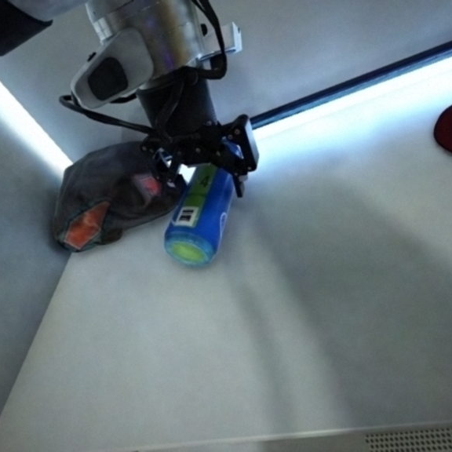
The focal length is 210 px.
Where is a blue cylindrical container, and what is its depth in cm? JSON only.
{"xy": [183, 233], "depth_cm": 24.1}
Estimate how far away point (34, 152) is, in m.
0.40
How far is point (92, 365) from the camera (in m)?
0.25
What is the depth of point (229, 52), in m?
0.25
